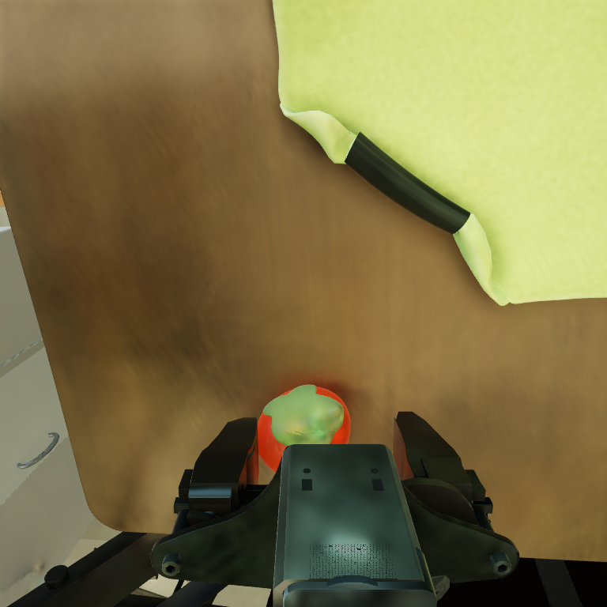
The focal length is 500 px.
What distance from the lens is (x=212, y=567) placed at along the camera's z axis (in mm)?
139

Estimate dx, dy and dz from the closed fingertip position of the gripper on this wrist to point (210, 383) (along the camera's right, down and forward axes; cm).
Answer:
(-5.1, -1.6, 2.9)

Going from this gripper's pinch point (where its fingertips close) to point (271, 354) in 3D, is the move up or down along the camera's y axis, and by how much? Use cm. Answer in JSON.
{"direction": "up", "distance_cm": 3.1}

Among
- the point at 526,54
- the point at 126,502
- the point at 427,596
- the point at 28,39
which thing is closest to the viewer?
the point at 427,596

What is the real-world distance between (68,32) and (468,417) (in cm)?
22.0

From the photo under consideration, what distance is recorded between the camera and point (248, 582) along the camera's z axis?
0.140 m

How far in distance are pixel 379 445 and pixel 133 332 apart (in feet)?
0.455

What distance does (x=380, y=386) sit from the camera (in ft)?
0.713

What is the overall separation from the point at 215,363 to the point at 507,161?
5.68 inches

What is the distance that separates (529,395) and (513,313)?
0.038 m

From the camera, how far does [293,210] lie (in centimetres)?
19.5

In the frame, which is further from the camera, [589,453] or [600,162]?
[589,453]

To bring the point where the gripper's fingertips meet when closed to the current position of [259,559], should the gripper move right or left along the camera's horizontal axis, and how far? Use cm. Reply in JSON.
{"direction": "left", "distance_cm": 2.1}

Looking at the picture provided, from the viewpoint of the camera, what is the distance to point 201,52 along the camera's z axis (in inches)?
7.06

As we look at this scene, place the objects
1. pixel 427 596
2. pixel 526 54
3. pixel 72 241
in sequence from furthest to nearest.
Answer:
pixel 72 241 → pixel 526 54 → pixel 427 596

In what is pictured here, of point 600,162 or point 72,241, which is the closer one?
point 600,162

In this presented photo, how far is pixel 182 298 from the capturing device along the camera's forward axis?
21.6 cm

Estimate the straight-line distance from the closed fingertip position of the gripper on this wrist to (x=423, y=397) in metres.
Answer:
0.048

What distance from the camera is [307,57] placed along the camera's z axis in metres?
0.173

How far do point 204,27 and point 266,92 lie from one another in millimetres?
31

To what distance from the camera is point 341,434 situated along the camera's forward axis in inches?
7.69

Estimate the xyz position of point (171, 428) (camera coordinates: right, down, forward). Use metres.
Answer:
(-0.064, 0.061, 0.242)

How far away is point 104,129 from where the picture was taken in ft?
0.637

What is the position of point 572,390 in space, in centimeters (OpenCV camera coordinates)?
(11.1, 3.6, 20.5)

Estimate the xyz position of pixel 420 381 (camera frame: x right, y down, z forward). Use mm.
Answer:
(50, 33, 214)

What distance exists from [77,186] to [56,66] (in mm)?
45

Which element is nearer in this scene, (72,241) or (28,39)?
(28,39)
